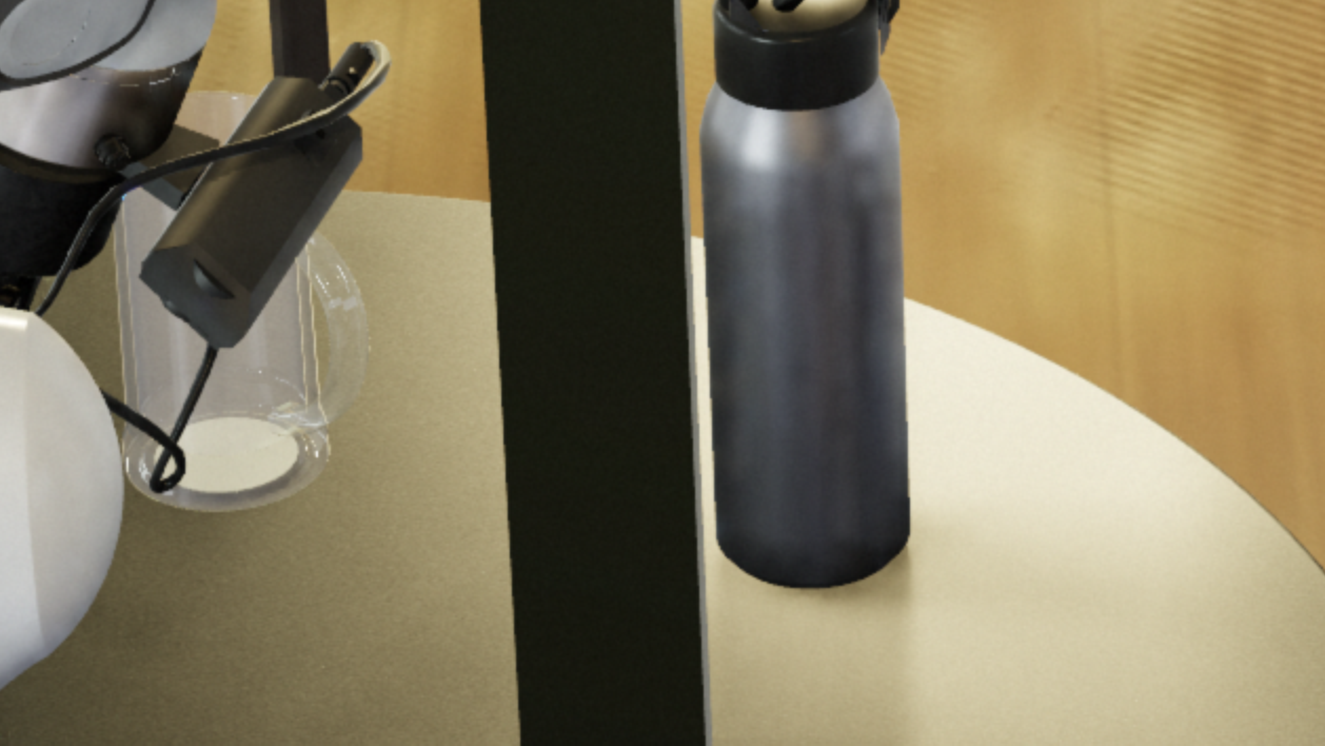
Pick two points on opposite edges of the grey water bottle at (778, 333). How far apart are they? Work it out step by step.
Real size ≈ 8.0 cm
Edges: (708, 336), (905, 328)
Size in pixels = √((905 - 708)² + (336 - 328)²) = 197 px
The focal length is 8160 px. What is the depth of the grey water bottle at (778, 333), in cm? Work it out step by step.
Distance = focal length × real size / size in pixels = 8160 × 8.0 / 197 = 331.4 cm
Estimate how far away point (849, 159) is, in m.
3.225
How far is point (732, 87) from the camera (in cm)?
322.3
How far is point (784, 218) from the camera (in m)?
3.230
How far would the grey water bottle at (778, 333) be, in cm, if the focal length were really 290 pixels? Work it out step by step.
Distance = focal length × real size / size in pixels = 290 × 8.0 / 197 = 11.8 cm
